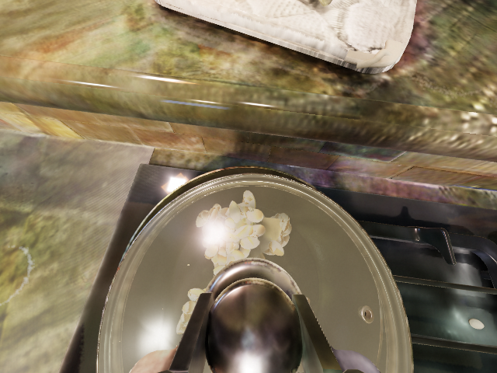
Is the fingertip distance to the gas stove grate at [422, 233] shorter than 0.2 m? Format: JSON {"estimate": false}
